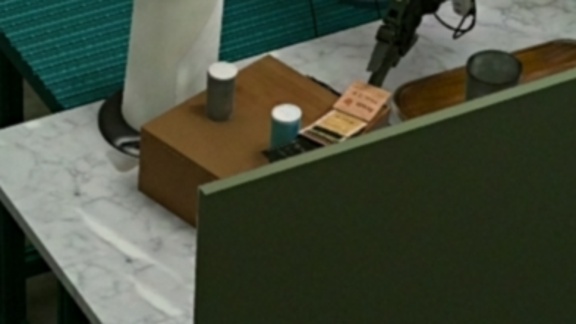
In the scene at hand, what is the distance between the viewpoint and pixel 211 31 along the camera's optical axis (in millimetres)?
4248

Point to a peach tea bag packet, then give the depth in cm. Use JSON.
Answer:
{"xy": [361, 93], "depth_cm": 418.1}

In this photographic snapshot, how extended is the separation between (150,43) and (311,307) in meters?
0.662

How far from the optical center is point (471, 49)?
4.608 meters

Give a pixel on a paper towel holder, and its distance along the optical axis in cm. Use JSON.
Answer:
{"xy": [123, 144], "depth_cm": 432.9}

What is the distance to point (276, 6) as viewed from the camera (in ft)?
15.406

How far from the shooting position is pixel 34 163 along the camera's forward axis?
169.35 inches

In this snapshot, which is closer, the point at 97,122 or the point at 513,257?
the point at 513,257

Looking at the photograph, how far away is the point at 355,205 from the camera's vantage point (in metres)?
3.691

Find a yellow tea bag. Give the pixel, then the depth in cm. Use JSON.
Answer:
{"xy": [337, 122], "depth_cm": 410.3}

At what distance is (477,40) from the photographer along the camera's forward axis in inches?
182.25

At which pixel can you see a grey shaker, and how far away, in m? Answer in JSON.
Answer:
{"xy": [219, 97], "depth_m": 4.169}

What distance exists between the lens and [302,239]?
3.676m

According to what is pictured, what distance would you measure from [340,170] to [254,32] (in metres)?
1.030

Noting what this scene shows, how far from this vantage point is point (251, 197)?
3.575 meters

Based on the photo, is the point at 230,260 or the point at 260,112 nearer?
the point at 230,260

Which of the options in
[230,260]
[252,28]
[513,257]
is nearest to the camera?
[230,260]

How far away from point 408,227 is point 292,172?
0.259 meters

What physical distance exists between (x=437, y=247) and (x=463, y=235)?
0.044 meters

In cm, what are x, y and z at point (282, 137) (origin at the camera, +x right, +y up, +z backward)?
(-0.9, 3.8, -408.5)

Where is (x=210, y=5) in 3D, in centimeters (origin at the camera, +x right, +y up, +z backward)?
(-12.1, 24.4, -420.8)
